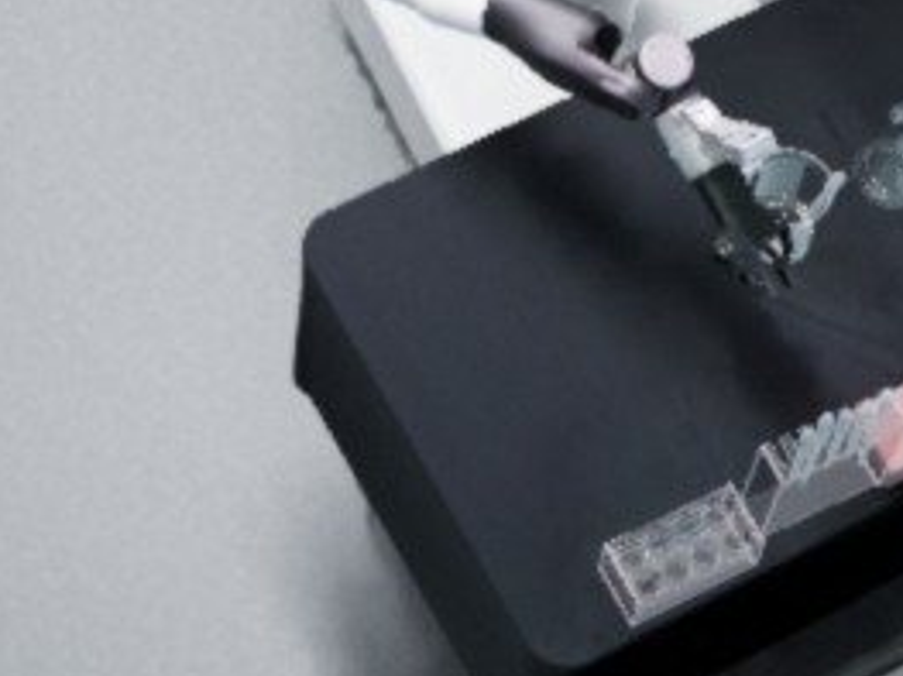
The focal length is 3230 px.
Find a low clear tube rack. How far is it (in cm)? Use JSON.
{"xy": [691, 564], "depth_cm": 339.7}
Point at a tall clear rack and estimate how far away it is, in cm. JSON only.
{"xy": [781, 506], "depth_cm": 349.4}
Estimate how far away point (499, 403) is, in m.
3.526
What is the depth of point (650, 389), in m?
3.548
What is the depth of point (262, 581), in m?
4.195
